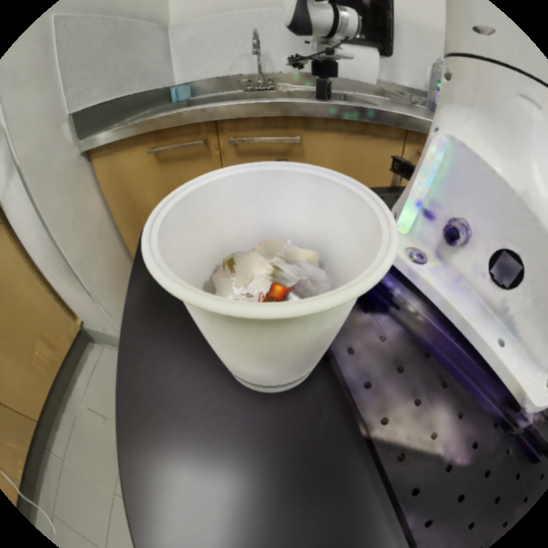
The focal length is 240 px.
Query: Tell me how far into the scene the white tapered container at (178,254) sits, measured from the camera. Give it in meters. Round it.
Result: ~0.10 m
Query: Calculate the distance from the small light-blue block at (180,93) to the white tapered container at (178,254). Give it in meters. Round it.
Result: ~1.23 m
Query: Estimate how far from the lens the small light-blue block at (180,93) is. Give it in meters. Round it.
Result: ~0.87 m
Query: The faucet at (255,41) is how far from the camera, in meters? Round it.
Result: ~0.60 m
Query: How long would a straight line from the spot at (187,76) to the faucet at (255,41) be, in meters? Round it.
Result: ~0.50 m
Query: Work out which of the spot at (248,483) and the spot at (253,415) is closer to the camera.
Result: The spot at (248,483)
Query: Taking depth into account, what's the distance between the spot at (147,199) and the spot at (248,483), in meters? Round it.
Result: ~0.77 m
